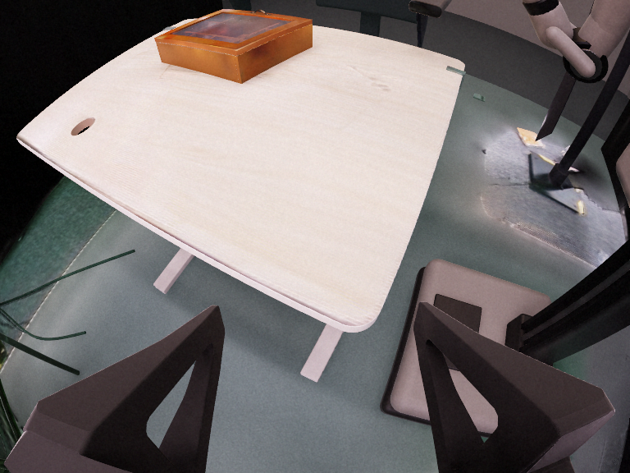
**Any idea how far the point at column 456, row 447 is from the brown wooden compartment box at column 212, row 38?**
about 611mm

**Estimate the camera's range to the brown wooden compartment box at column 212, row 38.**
about 458mm

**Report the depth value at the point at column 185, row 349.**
about 79mm

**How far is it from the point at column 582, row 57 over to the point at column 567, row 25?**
about 59mm

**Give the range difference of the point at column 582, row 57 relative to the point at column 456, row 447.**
about 235mm

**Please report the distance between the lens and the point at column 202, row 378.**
about 95mm

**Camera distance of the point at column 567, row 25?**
about 306mm

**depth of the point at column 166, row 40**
about 473mm

